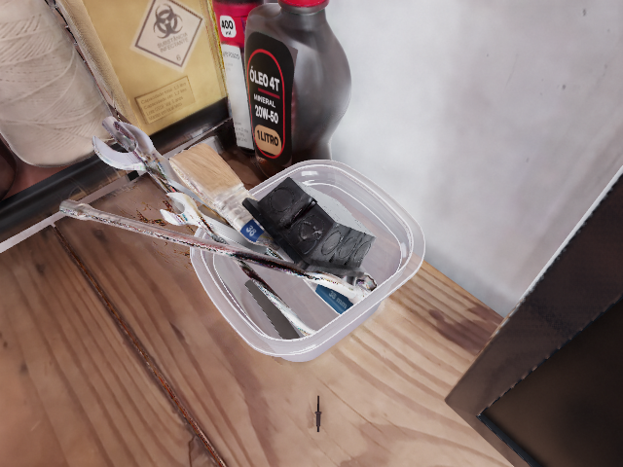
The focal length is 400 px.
The nearer to the camera, of the small spanner near column 231, row 233 and point column 613, row 415, is point column 613, row 415.
In this image, the depth of the black oil bottle near column 295, row 66 is roughly 37.3 cm.
From the open-ended spanner near column 145, row 157 to the small spanner near column 231, row 233 it is 9.7 cm.
